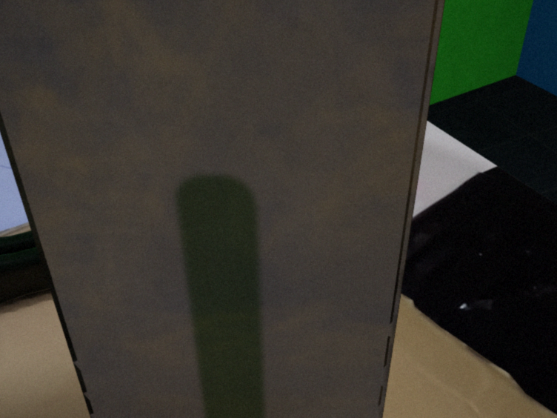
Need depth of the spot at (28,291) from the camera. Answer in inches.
In this image, the depth of the spot at (28,291) is roughly 17.7 inches.

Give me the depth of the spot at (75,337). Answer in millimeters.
From the lens, the spot at (75,337) is about 122 millimeters away.

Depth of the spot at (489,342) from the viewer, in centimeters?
Relative to the camera, the spot at (489,342) sits at a depth of 43.0 centimeters.

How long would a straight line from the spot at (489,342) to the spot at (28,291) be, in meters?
Between the spot at (489,342) and the spot at (28,291), the distance is 0.310 meters.

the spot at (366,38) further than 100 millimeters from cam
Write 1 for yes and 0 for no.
0

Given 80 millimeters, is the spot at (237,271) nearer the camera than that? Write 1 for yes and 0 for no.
0

